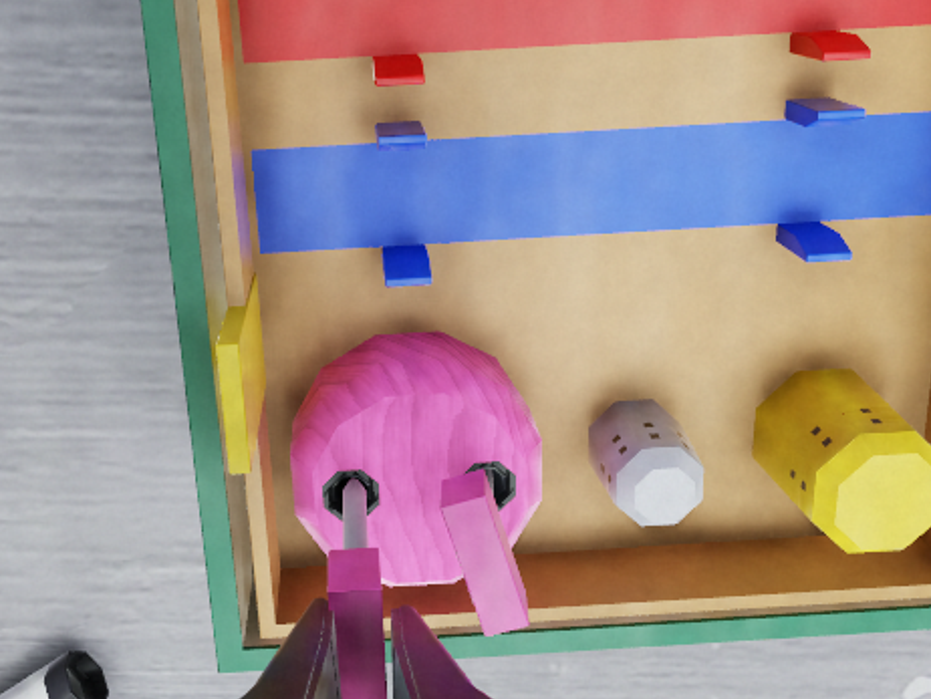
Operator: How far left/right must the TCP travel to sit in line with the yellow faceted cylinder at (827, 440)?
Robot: Right by 8.3 centimeters.
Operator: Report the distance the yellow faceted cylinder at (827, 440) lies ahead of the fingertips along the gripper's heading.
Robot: 3.7 centimeters.
